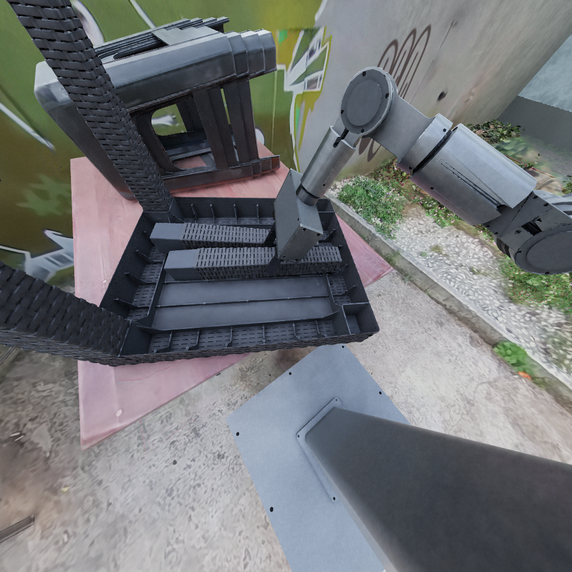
Along the camera's viewing axis, the dark grey table leg near x=31, y=307 is 193 mm out.
The 3D distance between the spot at x=385, y=335 and the dark grey table leg near x=31, y=307 comes to 1440 mm.
The actual distance between the spot at x=27, y=495 and the spot at x=313, y=25 is close to 2567 mm.
The real-world distance between the spot at x=280, y=4 and the spot at x=186, y=325 is approximately 1470 mm.
Going straight from the spot at x=91, y=364 to the spot at x=9, y=451 covers 1117 mm.
